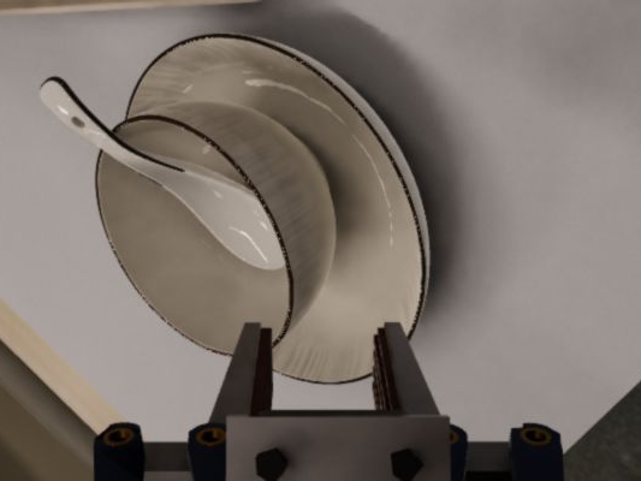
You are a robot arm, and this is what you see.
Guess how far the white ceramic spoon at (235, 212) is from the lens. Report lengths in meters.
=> 0.385 m
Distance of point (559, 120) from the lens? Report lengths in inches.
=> 12.0 in
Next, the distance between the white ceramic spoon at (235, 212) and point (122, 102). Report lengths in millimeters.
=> 119 mm
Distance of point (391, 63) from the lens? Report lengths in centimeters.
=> 33.8 cm
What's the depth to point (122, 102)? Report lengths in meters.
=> 0.455 m
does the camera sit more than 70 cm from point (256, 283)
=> no
